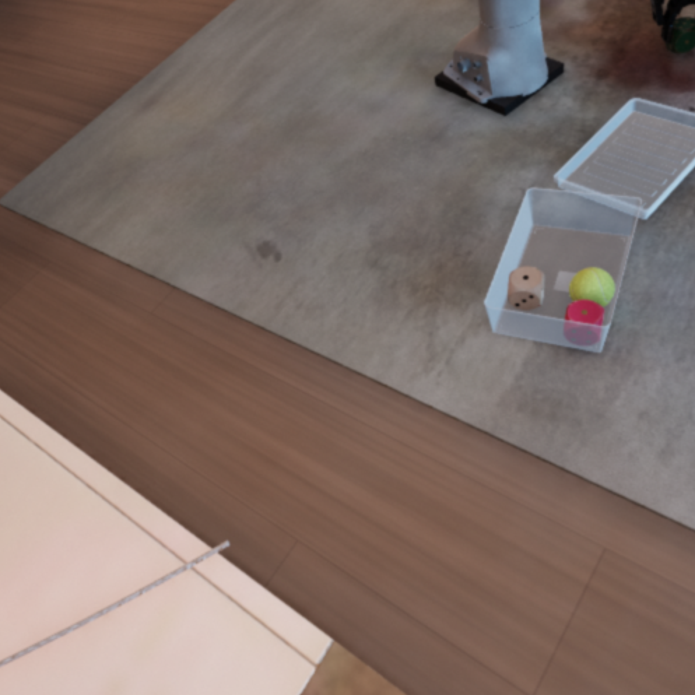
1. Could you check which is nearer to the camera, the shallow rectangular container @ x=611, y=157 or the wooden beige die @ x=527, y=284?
The wooden beige die
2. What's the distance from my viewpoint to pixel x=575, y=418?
Approximately 89.2 centimeters
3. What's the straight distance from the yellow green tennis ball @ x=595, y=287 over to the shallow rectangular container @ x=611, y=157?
Approximately 35.7 centimeters
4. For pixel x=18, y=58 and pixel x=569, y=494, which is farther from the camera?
Pixel x=18, y=58
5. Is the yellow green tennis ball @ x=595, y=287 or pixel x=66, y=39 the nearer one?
The yellow green tennis ball @ x=595, y=287
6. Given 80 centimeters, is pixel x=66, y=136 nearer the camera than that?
No
